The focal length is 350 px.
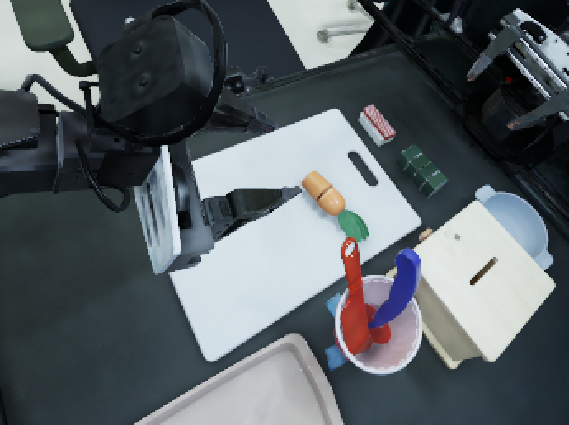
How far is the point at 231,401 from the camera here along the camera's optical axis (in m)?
0.48

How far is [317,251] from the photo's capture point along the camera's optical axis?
54.9 centimetres

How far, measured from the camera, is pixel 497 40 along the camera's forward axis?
33.6cm

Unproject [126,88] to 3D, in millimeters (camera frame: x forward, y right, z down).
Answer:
(181, -70, -62)

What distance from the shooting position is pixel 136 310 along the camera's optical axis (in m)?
0.53

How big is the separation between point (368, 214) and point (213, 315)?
259 mm

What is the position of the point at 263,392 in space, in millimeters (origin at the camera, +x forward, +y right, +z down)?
(486, -10, 203)

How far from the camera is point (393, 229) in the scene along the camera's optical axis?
56.4cm

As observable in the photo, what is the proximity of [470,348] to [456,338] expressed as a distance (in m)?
0.02

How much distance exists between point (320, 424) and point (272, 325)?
12.4 cm

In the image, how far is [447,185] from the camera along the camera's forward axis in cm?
60.8

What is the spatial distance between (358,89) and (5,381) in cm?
64.4

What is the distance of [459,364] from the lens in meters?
0.49

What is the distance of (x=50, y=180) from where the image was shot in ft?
0.78
